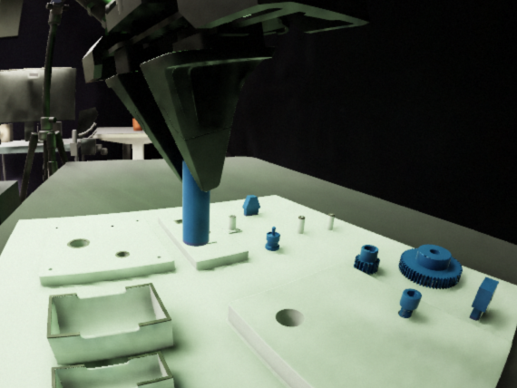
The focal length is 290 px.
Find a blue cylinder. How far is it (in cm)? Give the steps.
Position in the image: (192, 210)
Edge pixels: (182, 203), (210, 203)
Apparent size = 210 - 182 = 28 px
Real size ≈ 1.6 cm
Distance = focal length · real size / apparent size = 290 · 1.6 / 28 = 16.6 cm
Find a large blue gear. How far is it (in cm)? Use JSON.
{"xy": [422, 264], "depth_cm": 18.9}
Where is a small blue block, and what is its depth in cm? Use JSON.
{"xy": [482, 299], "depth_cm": 11.6}
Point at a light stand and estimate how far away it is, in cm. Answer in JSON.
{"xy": [49, 147], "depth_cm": 67.6}
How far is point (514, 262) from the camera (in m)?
0.182
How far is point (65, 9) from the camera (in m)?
0.651
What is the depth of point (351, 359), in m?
0.104
